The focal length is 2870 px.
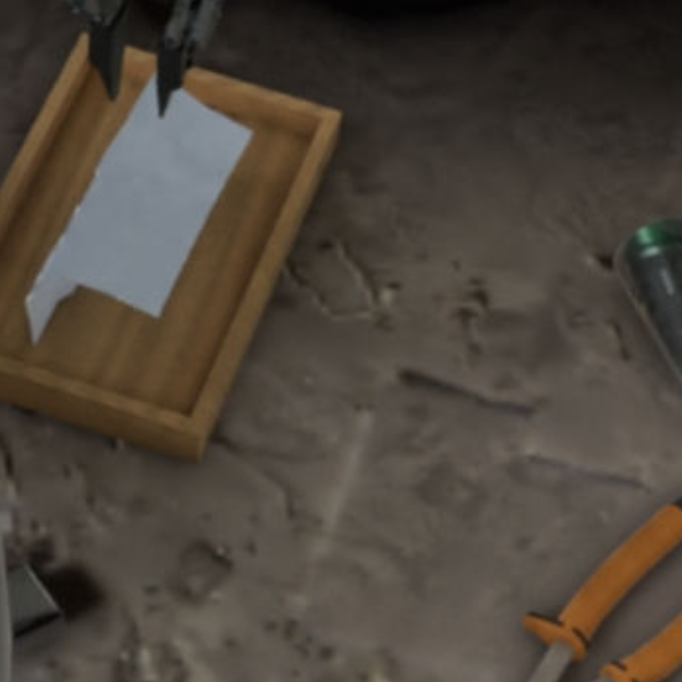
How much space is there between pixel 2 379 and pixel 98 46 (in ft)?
0.581

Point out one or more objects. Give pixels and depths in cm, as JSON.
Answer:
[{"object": "white sheet", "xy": [187, 167], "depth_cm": 147.1}, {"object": "wooden tray", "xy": [12, 379], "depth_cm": 142.7}]

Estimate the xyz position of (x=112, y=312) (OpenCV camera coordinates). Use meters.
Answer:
(-0.118, -0.015, 1.474)

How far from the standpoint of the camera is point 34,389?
1427 millimetres

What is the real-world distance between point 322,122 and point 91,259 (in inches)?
7.52

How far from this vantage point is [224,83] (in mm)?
1555

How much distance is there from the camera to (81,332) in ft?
4.805

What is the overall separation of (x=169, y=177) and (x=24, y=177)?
0.092 m

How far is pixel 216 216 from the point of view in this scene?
4.987 ft

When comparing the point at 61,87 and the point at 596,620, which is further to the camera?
the point at 61,87

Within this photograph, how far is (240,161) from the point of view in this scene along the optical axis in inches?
60.81

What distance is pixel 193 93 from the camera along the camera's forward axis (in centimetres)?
156.4

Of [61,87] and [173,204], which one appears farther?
[61,87]

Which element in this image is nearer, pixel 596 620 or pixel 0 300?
pixel 596 620

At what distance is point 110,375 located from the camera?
145.0cm

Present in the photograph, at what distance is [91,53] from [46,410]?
0.184m

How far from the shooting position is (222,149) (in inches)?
58.68

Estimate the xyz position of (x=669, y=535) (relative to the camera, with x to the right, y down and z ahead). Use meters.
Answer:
(0.160, 0.095, 1.410)
